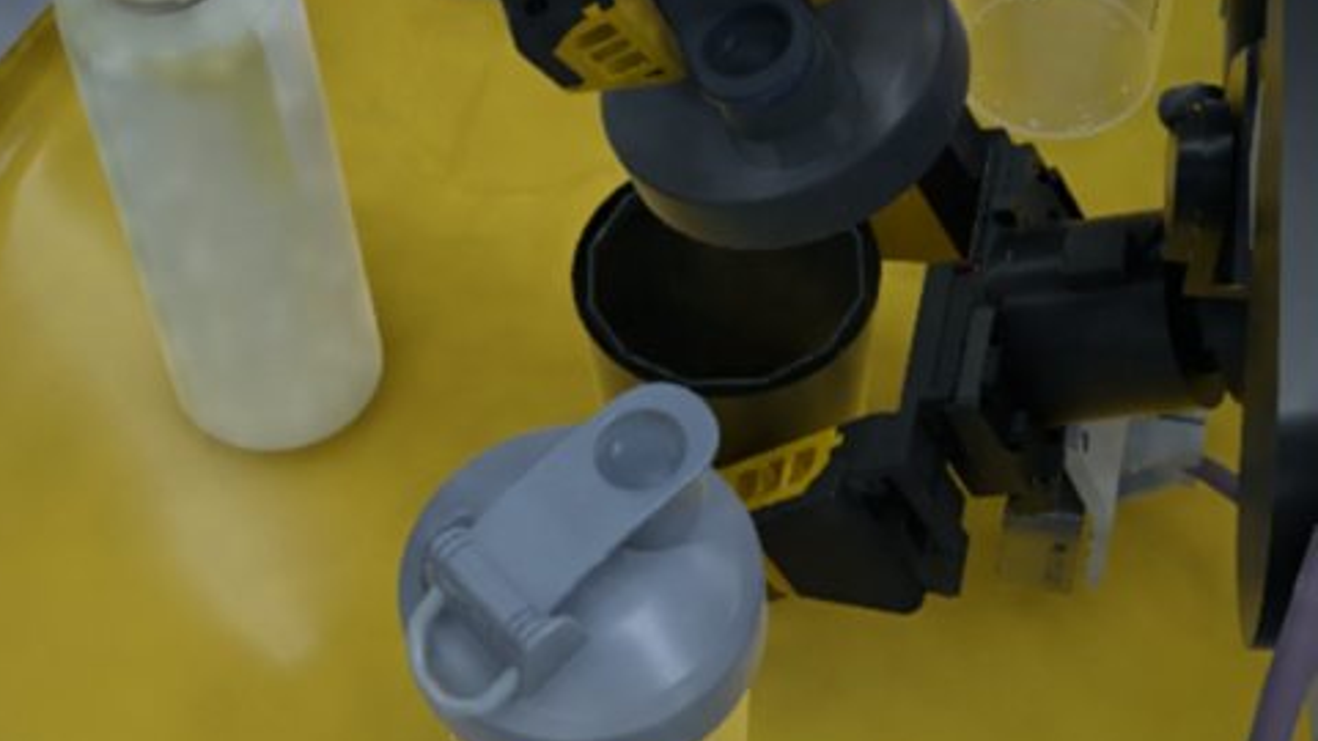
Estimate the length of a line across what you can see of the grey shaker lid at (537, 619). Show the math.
True size ≈ 9.5 cm
Edge pixels: (409, 671), (757, 532)
Apparent size = sqrt((757 - 409)^2 + (671 - 532)^2) = 375 px
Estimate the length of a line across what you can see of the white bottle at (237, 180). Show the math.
True size ≈ 6.9 cm
Edge pixels: (118, 214), (337, 152)
Apparent size = sqrt((337 - 118)^2 + (214 - 152)^2) = 228 px
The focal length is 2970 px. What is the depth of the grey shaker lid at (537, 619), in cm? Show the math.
Distance = focal length * true size / apparent size = 2970 * 9.5 / 375 = 75.2 cm
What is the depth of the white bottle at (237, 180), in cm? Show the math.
Distance = focal length * true size / apparent size = 2970 * 6.9 / 228 = 89.9 cm
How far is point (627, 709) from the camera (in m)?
0.72
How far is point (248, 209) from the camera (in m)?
0.88
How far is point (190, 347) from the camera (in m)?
0.94
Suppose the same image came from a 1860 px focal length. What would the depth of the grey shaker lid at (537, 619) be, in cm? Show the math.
Distance = focal length * true size / apparent size = 1860 * 9.5 / 375 = 47.1 cm
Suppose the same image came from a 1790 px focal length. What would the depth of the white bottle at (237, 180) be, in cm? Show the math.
Distance = focal length * true size / apparent size = 1790 * 6.9 / 228 = 54.2 cm
